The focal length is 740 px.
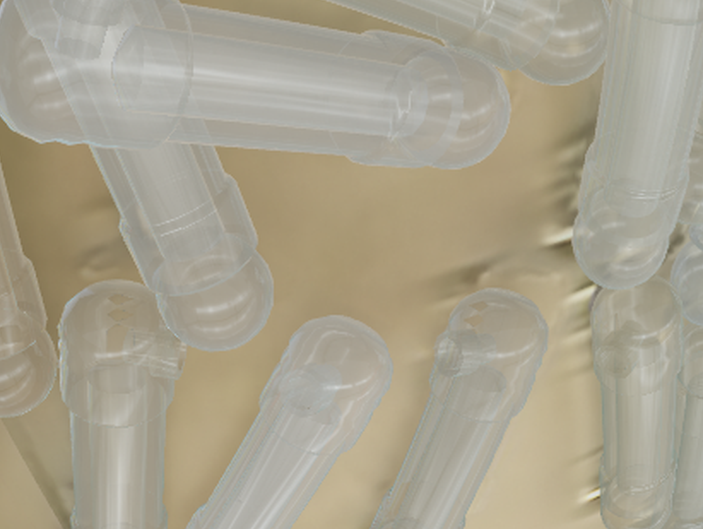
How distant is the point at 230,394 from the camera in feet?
0.563

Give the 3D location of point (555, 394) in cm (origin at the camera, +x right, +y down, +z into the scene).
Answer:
(5.7, 3.6, 19.9)

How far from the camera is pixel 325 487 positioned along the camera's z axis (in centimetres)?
19.3

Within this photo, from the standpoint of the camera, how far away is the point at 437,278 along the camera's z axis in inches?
6.72

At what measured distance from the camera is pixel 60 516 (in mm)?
179

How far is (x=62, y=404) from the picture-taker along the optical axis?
0.533 feet

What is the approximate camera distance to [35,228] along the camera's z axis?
141 millimetres

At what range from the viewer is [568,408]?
0.203 metres

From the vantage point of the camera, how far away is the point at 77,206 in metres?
0.141

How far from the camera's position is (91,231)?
5.68 inches

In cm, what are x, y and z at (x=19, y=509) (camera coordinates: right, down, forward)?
(-7.6, 6.2, 16.1)

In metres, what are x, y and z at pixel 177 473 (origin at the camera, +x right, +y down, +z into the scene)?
(-0.041, 0.054, 0.180)
